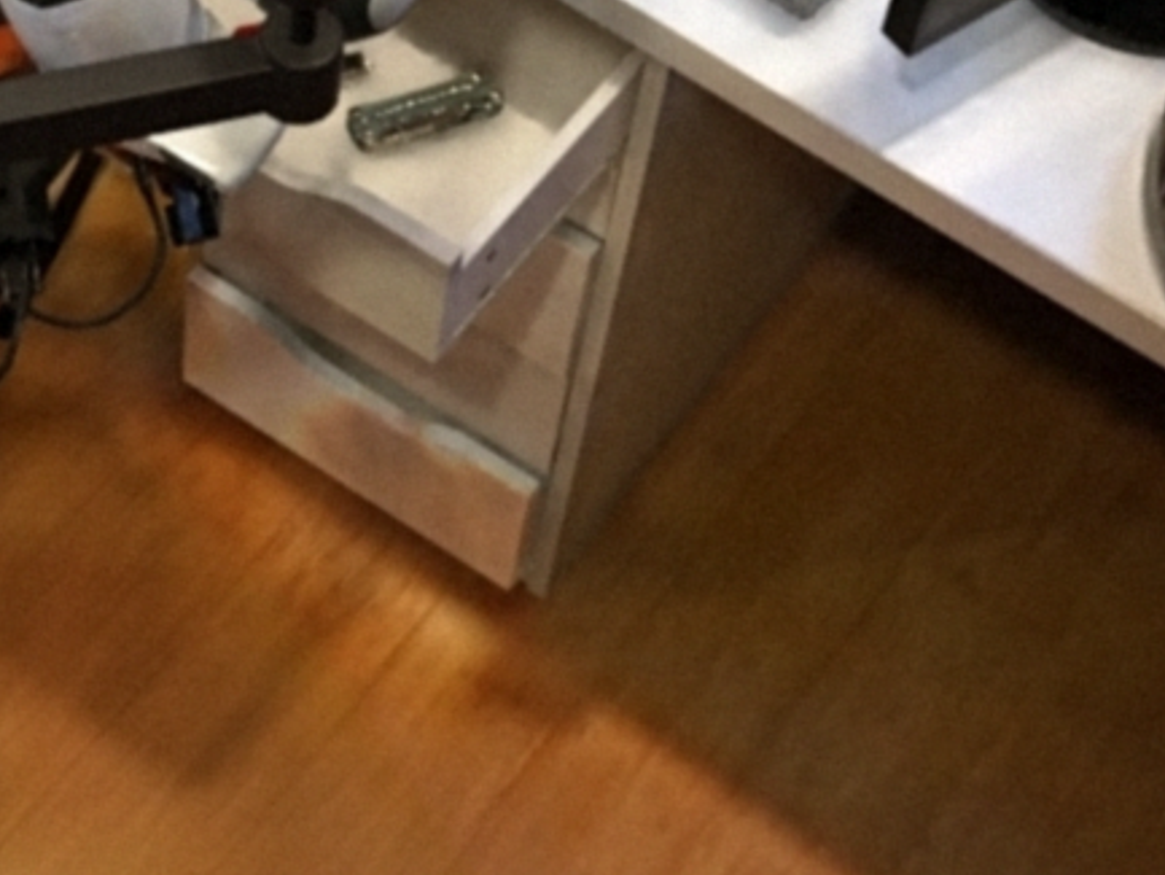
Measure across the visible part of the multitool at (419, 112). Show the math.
Real span ~ 10.0 cm
Opposite edges: (347, 132), (500, 90)
Span in the image = sqrt((500 - 347)**2 + (132 - 90)**2) = 159 px
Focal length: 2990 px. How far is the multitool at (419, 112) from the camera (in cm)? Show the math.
Depth = focal length * real span / span in the image = 2990 * 10.0 / 159 = 188.1 cm
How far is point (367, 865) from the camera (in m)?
2.225
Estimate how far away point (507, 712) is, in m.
2.311
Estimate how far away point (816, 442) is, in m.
2.486
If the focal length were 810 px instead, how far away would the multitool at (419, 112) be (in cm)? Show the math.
Depth = focal length * real span / span in the image = 810 * 10.0 / 159 = 50.9 cm
